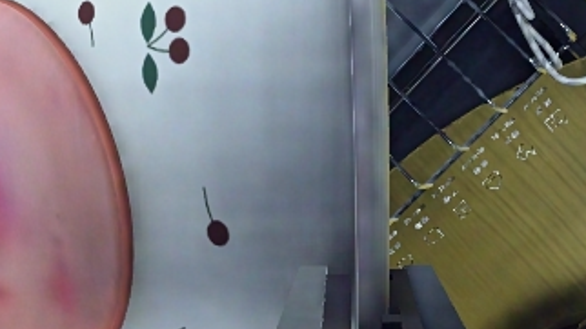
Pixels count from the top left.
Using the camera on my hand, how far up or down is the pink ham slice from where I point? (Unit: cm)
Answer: up 0.7
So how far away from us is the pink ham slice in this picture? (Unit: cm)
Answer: 10.4
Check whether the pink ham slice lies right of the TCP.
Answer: no
